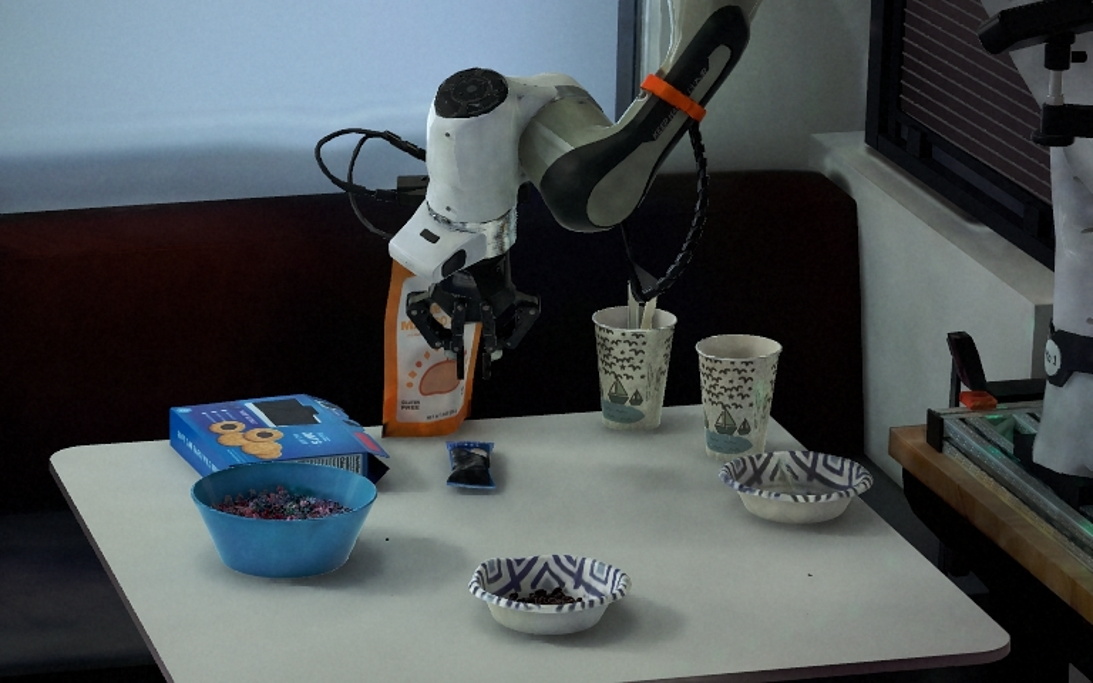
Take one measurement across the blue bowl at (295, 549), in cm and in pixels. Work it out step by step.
Physical size ≈ 15.0 cm
Edges: (203, 520), (363, 520)
Apparent size = 363 - 203 = 160 px
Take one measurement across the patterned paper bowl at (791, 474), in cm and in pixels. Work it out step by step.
Physical size ≈ 13.5 cm
Edges: (731, 487), (869, 487)
Apparent size = 869 - 731 = 138 px
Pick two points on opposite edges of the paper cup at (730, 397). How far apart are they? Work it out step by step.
Physical size ≈ 7.2 cm
Edges: (701, 400), (772, 393)
Apparent size = √((772 - 701)² + (400 - 393)²) = 71 px
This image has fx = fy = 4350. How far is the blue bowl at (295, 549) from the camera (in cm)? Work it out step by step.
Depth = focal length × physical size / apparent size = 4350 × 15.0 / 160 = 407.8 cm
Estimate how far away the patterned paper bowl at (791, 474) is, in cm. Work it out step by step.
Depth = focal length × physical size / apparent size = 4350 × 13.5 / 138 = 425.5 cm
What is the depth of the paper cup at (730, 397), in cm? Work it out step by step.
Depth = focal length × physical size / apparent size = 4350 × 7.2 / 71 = 441.1 cm
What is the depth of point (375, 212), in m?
5.134
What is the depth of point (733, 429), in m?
4.416
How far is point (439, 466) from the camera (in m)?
4.403
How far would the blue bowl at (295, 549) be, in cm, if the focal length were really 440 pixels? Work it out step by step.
Depth = focal length × physical size / apparent size = 440 × 15.0 / 160 = 41.2 cm
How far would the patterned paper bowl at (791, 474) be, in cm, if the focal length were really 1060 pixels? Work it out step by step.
Depth = focal length × physical size / apparent size = 1060 × 13.5 / 138 = 103.7 cm
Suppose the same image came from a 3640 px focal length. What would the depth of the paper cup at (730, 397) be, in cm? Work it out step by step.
Depth = focal length × physical size / apparent size = 3640 × 7.2 / 71 = 369.1 cm
